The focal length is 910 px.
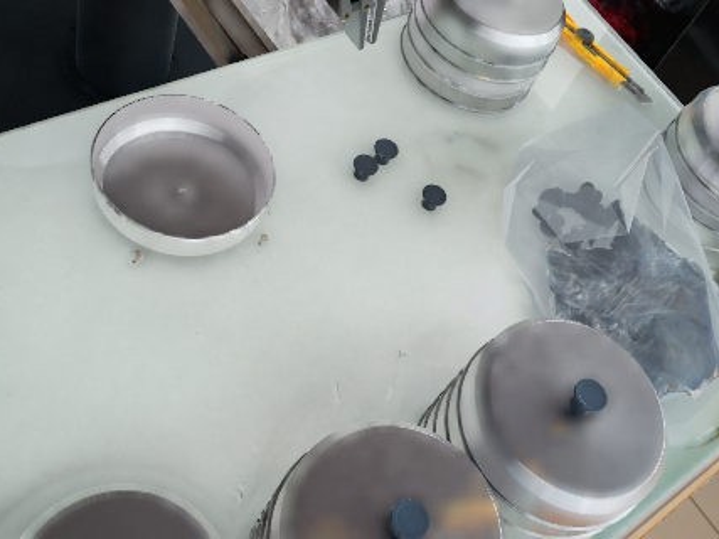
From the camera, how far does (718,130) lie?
35.34 inches

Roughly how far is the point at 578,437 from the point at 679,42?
155.4 cm

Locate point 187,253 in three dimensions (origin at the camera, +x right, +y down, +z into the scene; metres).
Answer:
(-0.143, -0.013, 0.756)

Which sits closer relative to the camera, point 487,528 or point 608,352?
point 487,528

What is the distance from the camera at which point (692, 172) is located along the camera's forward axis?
0.905 meters

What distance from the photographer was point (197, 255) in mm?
762

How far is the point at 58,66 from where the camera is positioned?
4.972ft

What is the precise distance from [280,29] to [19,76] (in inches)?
24.76

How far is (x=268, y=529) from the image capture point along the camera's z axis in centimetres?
57.1

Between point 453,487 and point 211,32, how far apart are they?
0.705m

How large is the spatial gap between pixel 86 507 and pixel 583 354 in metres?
0.361

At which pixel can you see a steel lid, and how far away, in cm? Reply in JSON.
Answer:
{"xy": [447, 51], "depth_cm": 91.6}

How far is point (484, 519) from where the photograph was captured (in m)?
0.579

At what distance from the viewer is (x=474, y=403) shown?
2.039 feet

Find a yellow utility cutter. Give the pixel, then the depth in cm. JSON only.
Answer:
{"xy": [620, 80], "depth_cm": 103.8}

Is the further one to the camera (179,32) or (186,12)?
(179,32)

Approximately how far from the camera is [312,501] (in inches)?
21.80

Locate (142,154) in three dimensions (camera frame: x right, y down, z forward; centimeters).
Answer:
(-19.4, -10.3, 81.2)
